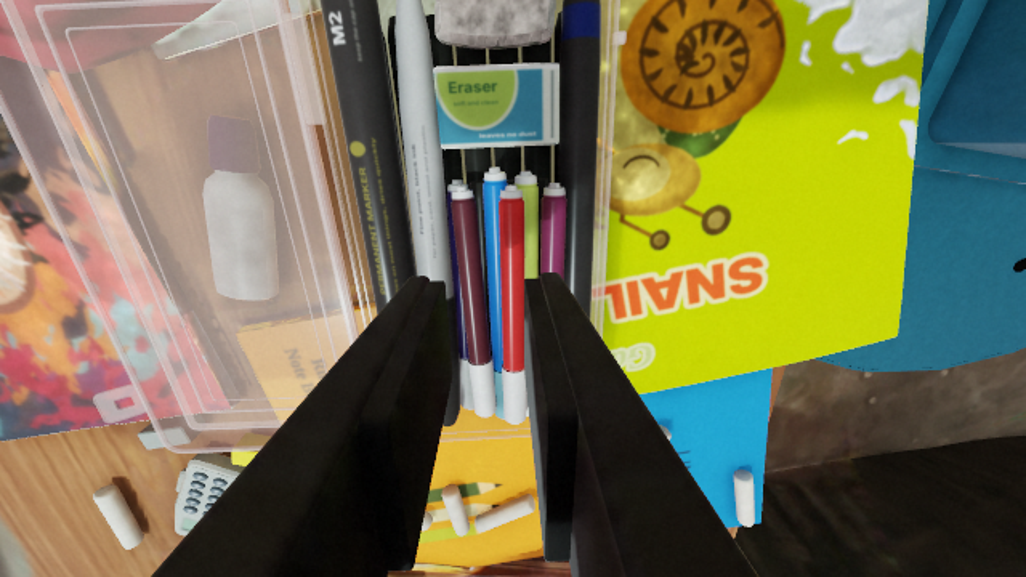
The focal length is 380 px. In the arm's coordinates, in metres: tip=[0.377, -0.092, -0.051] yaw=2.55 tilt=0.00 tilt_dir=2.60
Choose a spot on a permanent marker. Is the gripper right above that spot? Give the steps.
Permanent marker: at (366, 106)
Where the gripper would land: (491, 260)
Error right in the picture ~ -0.034 m
Error up in the picture ~ 0.045 m
Picture right, in the arm's axes = (cos(yaw), sin(yaw)) = (cos(2.55), sin(2.55)) = (-0.830, 0.558)
Picture up, in the arm's axes = (-sin(yaw), cos(yaw)) = (-0.558, -0.830)
Move = error right * picture right + error up * picture up = -0.034 * (-0.830, 0.558) + 0.045 * (-0.558, -0.830) = (0.003, -0.056) m
Goal = tip + move = (0.377, -0.092) + (0.003, -0.056) = (0.380, -0.148) m
Length of the move = sqrt(0.003**2 + (-0.056)**2) = 0.056 m
Lined up (within 0.02 m)? 0.056 >= 0.02, so no
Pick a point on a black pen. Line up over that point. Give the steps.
Black pen: at (582, 217)
Where the gripper would land: (491, 260)
Error right in the picture ~ 0.030 m
Error up in the picture ~ 0.013 m
Picture right, in the arm's axes = (cos(yaw), sin(yaw)) = (cos(2.55), sin(2.55)) = (-0.830, 0.558)
Picture up, in the arm's axes = (-sin(yaw), cos(yaw)) = (-0.558, -0.830)
Move = error right * picture right + error up * picture up = 0.030 * (-0.830, 0.558) + 0.013 * (-0.558, -0.830) = (-0.032, 0.006) m
Goal = tip + move = (0.377, -0.092) + (-0.032, 0.006) = (0.345, -0.086) m
Length of the move = sqrt((-0.032)**2 + 0.006**2) = 0.033 m
Lined up to begin with (within 0.02 m)? 0.033 >= 0.02, so no
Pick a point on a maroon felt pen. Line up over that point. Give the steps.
Maroon felt pen: at (476, 329)
Where the gripper would land: (491, 260)
Error right in the picture ~ -0.006 m
Error up in the picture ~ -0.025 m
Picture right, in the arm's axes = (cos(yaw), sin(yaw)) = (cos(2.55), sin(2.55)) = (-0.830, 0.558)
Picture up, in the arm's axes = (-sin(yaw), cos(yaw)) = (-0.558, -0.830)
Move = error right * picture right + error up * picture up = -0.006 * (-0.830, 0.558) + (-0.025) * (-0.558, -0.830) = (0.019, 0.017) m
Goal = tip + move = (0.377, -0.092) + (0.019, 0.017) = (0.396, -0.075) m
Length of the move = sqrt(0.019**2 + 0.017**2) = 0.025 m
Lined up to begin with (within 0.02 m)? 0.025 >= 0.02, so no
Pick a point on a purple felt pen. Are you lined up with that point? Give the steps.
Purple felt pen: at (555, 260)
Where the gripper would land: (491, 260)
Error right in the picture ~ 0.021 m
Error up in the picture ~ 0.000 m
Picture right, in the arm's axes = (cos(yaw), sin(yaw)) = (cos(2.55), sin(2.55)) = (-0.830, 0.558)
Picture up, in the arm's axes = (-sin(yaw), cos(yaw)) = (-0.558, -0.830)
Move = error right * picture right + error up * picture up = 0.021 * (-0.830, 0.558) + 0.000 * (-0.558, -0.830) = (-0.017, 0.012) m
Goal = tip + move = (0.377, -0.092) + (-0.017, 0.012) = (0.360, -0.080) m
Length of the move = sqrt((-0.017)**2 + 0.012**2) = 0.021 m
Lined up (within 0.02 m)? 0.021 >= 0.02, so no
